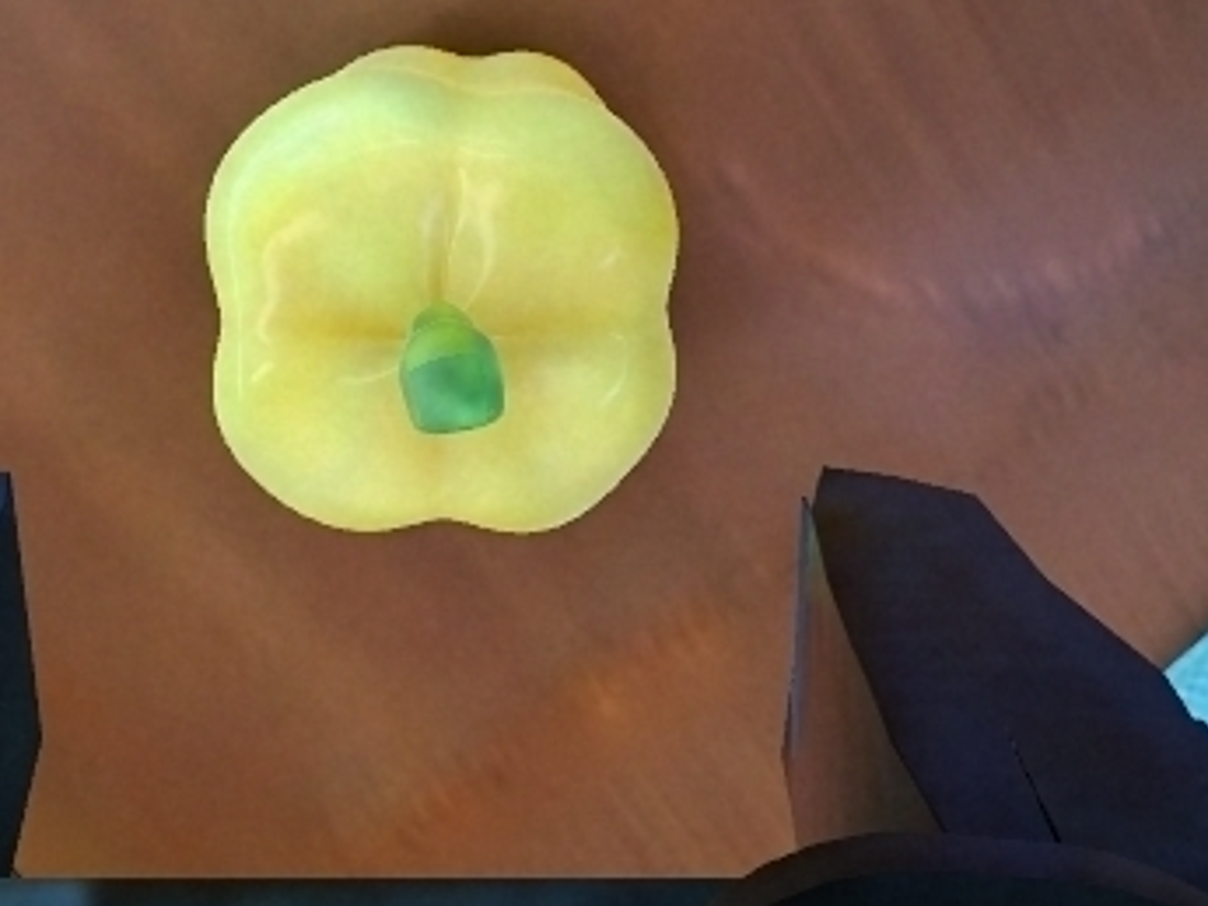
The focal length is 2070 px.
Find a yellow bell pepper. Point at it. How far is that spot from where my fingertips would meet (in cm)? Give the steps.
Where the fingertips would meet: pixel (412, 616), depth ≈ 14.3 cm
Yellow bell pepper: pixel (372, 376), depth ≈ 19.5 cm
Ahead = object depth - fingertip depth = 19.5 - 14.3 = 5.2 cm
Right of the fingertips ≈ -0.6 cm
Down from the fingertips ≈ -1.8 cm
Total distance = √(ahead² + right² + down²) = √(5.2² + (-0.6)² + (-1.8)²) = 5.5 cm
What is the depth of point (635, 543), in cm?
25.9
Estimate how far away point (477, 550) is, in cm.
25.9
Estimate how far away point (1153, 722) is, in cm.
10.4
